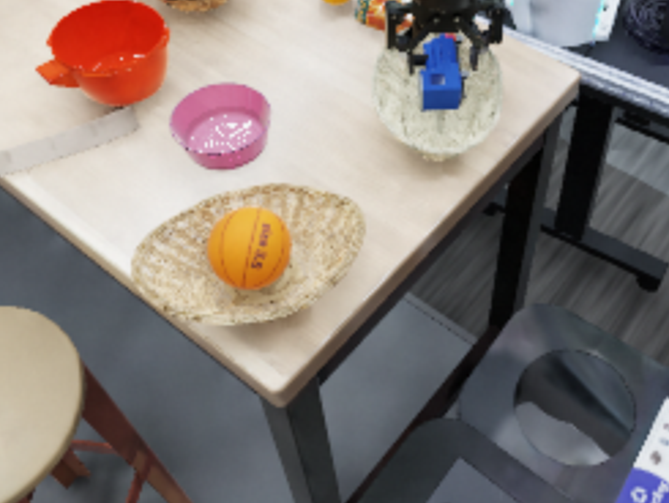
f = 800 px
What is the depth value of the dark gray recycling bin at (656, 441)? Answer in a sentence.

The camera is separated from the dark gray recycling bin at (656, 441) by 122.4 centimeters.

I'm trying to figure out how much farther back the surface at (506, 362) is than the surface at (372, 138). Any idea? Answer in a sentence.

Behind the surface at (372, 138), at a greater camera distance, sits the surface at (506, 362), by 31.1 centimeters.

What is the distance between the camera and the pink bowl at (228, 113)? Answer in a sentence.

Along the camera's viewing axis, the pink bowl at (228, 113) is 104.8 centimeters out.

